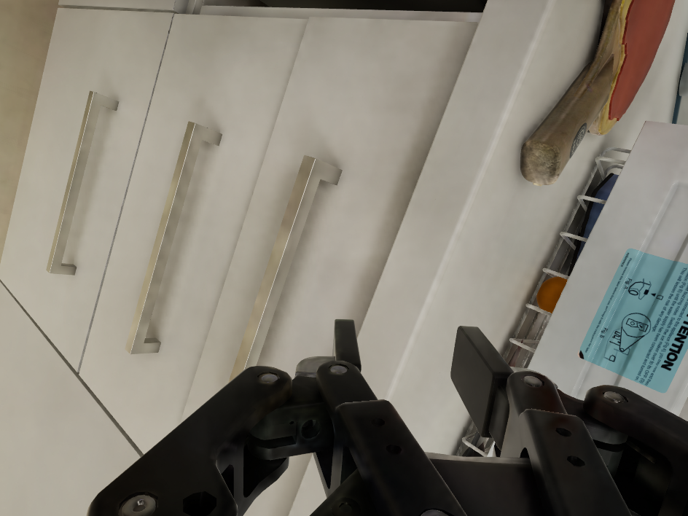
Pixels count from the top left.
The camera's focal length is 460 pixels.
- How much do the fingers need to go left or right to get in line with the red table tennis paddle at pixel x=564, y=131? Reply in plain English.
- Relative to the jaws, the side-to-side position of the red table tennis paddle is 11.2cm to the right.
- what's the side-to-side gap from the fingers to the spot at pixel x=236, y=315
Reply in plain English.
- In the left-right direction, the spot at pixel x=236, y=315 is displaced from the claw by 10.7cm to the left.
- gripper has to go right for the spot at pixel x=213, y=90?
- no
- How far in front of the end effector tip, along its axis, is the spot at pixel x=236, y=315? Reply in plain English.
- The fingertips would come level with the spot at pixel x=236, y=315 after a forward move of 21.9cm.
